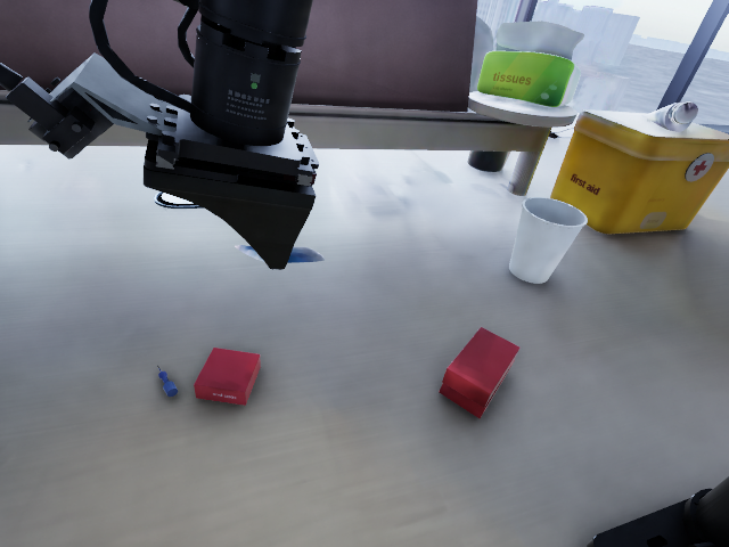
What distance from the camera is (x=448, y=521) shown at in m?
0.274

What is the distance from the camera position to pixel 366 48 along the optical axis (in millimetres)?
530

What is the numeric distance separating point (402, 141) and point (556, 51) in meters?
0.270

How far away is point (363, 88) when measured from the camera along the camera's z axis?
0.557 m

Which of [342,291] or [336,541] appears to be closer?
[336,541]

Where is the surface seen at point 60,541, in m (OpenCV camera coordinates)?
(-0.174, 0.154, 0.237)

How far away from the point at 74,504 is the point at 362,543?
0.179 meters

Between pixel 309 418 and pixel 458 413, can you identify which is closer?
pixel 309 418

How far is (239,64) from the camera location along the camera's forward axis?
8.47 inches

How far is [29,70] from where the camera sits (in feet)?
1.435

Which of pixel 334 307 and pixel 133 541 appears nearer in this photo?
pixel 133 541

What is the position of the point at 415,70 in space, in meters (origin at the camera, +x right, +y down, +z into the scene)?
(0.069, -0.278, 0.565)

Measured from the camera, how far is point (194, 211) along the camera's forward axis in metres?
0.560

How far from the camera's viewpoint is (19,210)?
1.668ft

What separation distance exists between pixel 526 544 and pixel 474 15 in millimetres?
590

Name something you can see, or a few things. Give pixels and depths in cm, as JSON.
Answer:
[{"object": "red staple box", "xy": [484, 362], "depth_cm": 35.0}, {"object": "white cup", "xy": [532, 253], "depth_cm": 49.5}, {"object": "small red box", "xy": [228, 377], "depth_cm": 32.4}, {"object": "green tissue pack", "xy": [524, 80], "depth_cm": 63.8}, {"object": "yellow box", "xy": [644, 131], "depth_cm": 59.0}]

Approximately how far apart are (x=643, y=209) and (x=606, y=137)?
12.9 cm

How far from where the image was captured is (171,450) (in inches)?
11.36
